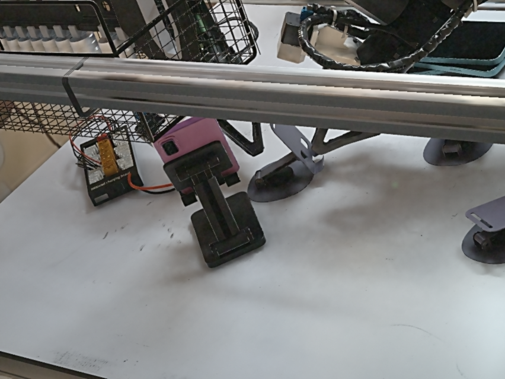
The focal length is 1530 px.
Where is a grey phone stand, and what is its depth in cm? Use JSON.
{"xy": [295, 178], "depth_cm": 176.1}
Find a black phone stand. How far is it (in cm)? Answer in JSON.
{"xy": [239, 233], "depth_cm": 166.1}
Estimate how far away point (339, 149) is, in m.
1.783
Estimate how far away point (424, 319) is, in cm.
146.6
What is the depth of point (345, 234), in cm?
163.3
